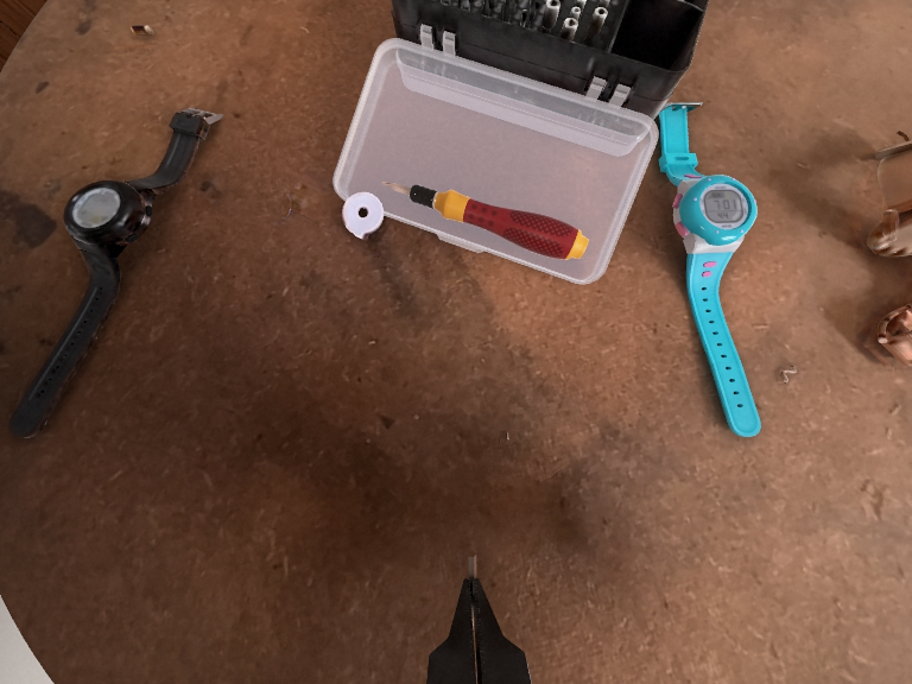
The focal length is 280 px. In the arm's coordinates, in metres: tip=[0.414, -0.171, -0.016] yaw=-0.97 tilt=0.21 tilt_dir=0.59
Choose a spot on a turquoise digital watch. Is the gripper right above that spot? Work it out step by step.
Turquoise digital watch: pixel (710, 235)
Spot straight below the gripper: (468, 546)
Offset right in the picture ≈ 0.129 m
Offset up in the picture ≈ 0.159 m
Picture right, in the arm's axes = (cos(yaw), sin(yaw)) = (cos(-0.97), sin(-0.97)) = (0.565, -0.825)
Picture up, in the arm's axes = (-sin(yaw), cos(yaw)) = (0.825, 0.565)
Move = offset right × picture right + offset up × picture up = 0.129 × (0.565, -0.825) + 0.159 × (0.825, 0.565) = (0.204, -0.017) m
Target = tip + move = (0.414, -0.171) + (0.204, -0.017) = (0.618, -0.188) m
Distance to move = √(0.204² + (-0.017)²) = 0.205 m
Lined up (within 0.02 m)? 0.205 ≥ 0.02, so no
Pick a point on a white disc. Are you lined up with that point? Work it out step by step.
White disc: pixel (362, 201)
Spot straight below the gripper: (468, 546)
Offset right in the picture ≈ -0.061 m
Offset up in the picture ≈ 0.187 m
Picture right, in the arm's axes = (cos(yaw), sin(yaw)) = (cos(-0.97), sin(-0.97)) = (0.565, -0.825)
Picture up, in the arm's axes = (-sin(yaw), cos(yaw)) = (0.825, 0.565)
Move = offset right × picture right + offset up × picture up = -0.061 × (0.565, -0.825) + 0.187 × (0.825, 0.565) = (0.120, 0.156) m
Target = tip + move = (0.414, -0.171) + (0.120, 0.156) = (0.534, -0.015) m
Distance to move = √(0.120² + 0.156²) = 0.197 m
Lined up (within 0.02 m)? 0.197 ≥ 0.02, so no
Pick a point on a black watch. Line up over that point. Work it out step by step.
Black watch: pixel (106, 219)
Spot straight below the gripper: (468, 546)
Offset right in the picture ≈ -0.196 m
Offset up in the picture ≈ 0.168 m
Picture right, in the arm's axes = (cos(yaw), sin(yaw)) = (cos(-0.97), sin(-0.97)) = (0.565, -0.825)
Picture up, in the arm's axes = (-sin(yaw), cos(yaw)) = (0.825, 0.565)
Move = offset right × picture right + offset up × picture up = -0.196 × (0.565, -0.825) + 0.168 × (0.825, 0.565) = (0.028, 0.257) m
Target = tip + move = (0.414, -0.171) + (0.028, 0.257) = (0.442, 0.086) m
Distance to move = √(0.028² + 0.257²) = 0.259 m
Lined up before moving (within 0.02 m)? 0.259 ≥ 0.02, so no
